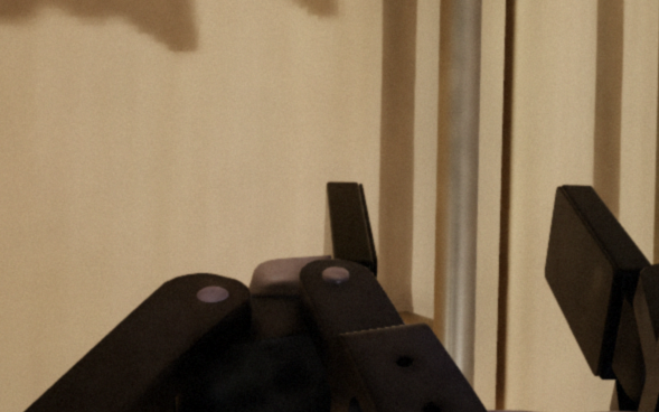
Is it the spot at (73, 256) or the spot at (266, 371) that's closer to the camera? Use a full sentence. Of the spot at (73, 256) and the spot at (266, 371), the one in front from the camera's view is the spot at (266, 371).
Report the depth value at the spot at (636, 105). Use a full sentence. From where the picture was taken, the spot at (636, 105) is about 30.6 centimeters away.
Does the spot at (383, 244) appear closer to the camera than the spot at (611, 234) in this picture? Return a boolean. false
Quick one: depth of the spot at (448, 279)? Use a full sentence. The photo places the spot at (448, 279) at a depth of 23.6 centimeters.
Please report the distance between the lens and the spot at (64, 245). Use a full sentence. The camera is separated from the spot at (64, 245) by 22.6 centimeters.
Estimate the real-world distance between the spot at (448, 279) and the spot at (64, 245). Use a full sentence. A string stretched from the spot at (448, 279) to the spot at (64, 245) would measure 10.6 centimeters.
